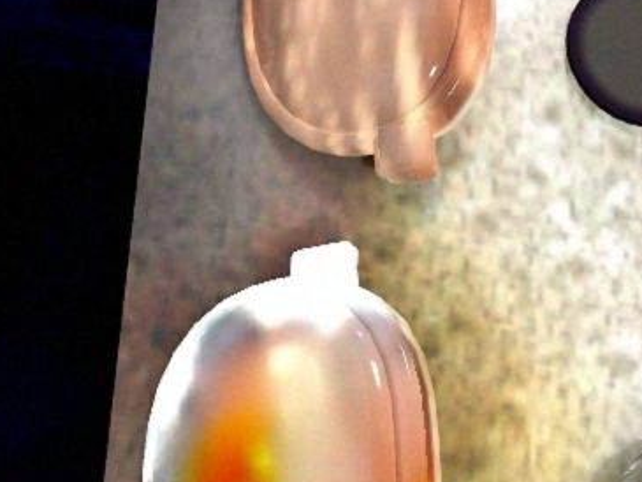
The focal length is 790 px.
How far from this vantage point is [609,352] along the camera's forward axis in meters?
0.145

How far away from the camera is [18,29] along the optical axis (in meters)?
0.826

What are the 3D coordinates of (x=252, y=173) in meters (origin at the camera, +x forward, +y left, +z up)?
(0.150, 0.013, 0.012)

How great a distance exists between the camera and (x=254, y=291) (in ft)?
0.443

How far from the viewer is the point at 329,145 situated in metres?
0.145

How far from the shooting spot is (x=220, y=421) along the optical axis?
12.5 cm

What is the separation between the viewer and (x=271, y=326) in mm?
129

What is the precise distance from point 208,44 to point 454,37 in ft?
0.161

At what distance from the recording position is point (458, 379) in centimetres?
14.2

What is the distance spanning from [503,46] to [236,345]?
0.082 meters

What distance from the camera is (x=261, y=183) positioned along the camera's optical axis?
149 millimetres

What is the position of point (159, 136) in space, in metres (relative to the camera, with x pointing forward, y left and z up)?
(0.151, 0.030, 0.019)

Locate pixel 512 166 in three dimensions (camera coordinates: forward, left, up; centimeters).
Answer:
(15.5, -3.8, 1.5)

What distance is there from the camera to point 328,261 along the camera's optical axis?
0.131 meters
